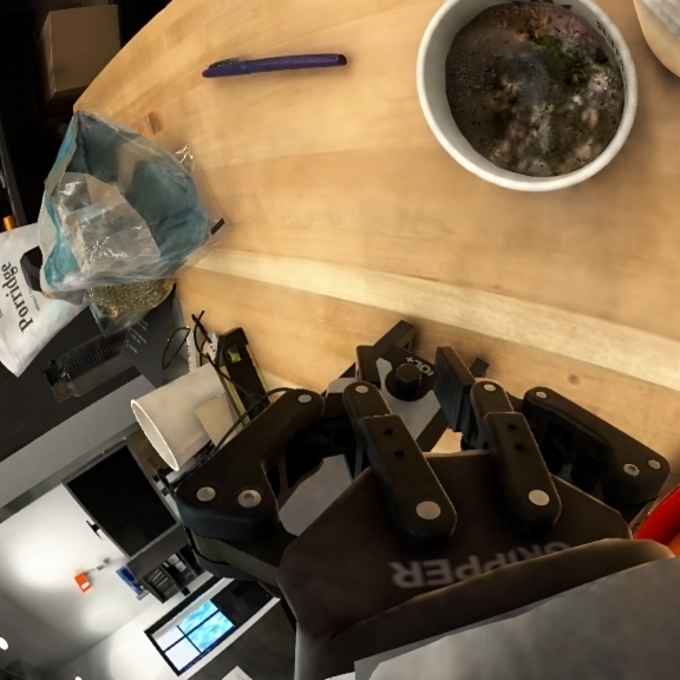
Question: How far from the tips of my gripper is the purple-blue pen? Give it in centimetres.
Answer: Approximately 18.8 centimetres.

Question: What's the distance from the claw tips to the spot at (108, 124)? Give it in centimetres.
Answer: Approximately 32.5 centimetres.

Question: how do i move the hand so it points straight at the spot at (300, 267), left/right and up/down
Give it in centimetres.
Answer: Left: 5.6 centimetres, then up: 1.6 centimetres.

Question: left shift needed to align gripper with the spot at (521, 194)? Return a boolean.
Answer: False

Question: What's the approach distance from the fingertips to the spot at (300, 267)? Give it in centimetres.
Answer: Approximately 13.8 centimetres.

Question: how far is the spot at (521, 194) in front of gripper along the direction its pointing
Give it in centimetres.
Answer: Approximately 2.5 centimetres.

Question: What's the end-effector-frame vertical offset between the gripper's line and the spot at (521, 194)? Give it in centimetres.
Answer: Up: 7.9 centimetres.

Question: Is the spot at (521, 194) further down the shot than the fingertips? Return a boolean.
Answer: False.

